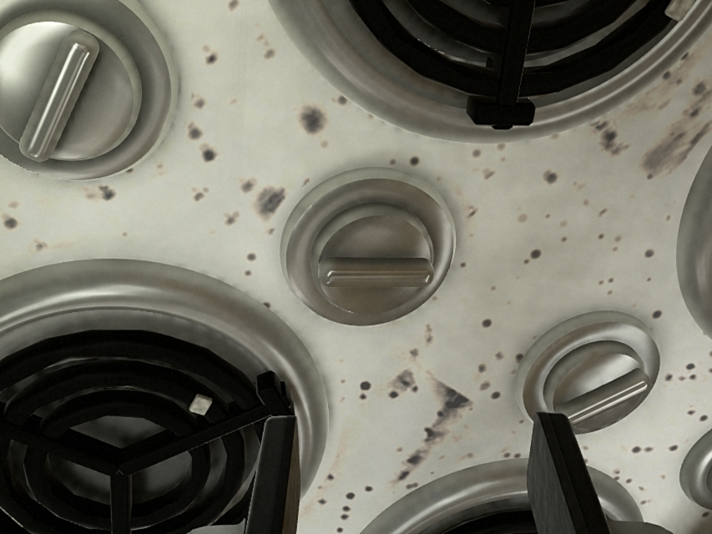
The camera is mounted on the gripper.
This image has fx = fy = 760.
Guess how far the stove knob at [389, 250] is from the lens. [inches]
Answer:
8.5
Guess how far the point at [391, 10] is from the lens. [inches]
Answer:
7.4
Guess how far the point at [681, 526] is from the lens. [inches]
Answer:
12.7
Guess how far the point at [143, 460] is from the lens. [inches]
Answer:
9.2
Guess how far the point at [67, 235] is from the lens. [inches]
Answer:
8.3
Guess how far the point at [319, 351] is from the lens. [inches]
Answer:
9.6
